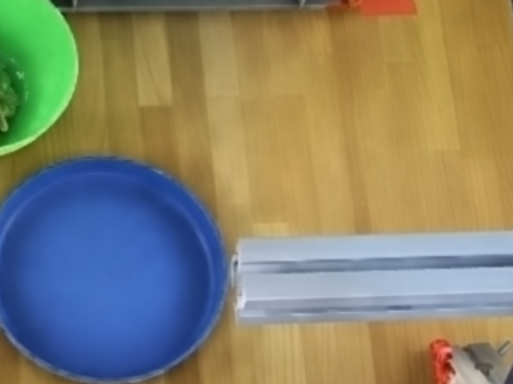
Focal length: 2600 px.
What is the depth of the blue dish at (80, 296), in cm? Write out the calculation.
Actual span: about 18.1 cm
Opposite edges: (104, 156), (104, 383)
Span in pixels = 383 - 156 = 227 px
Depth = focal length * actual span / span in pixels = 2600 * 18.1 / 227 = 207.3 cm
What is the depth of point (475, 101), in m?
2.097
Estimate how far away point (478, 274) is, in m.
1.523
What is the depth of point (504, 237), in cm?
153.7
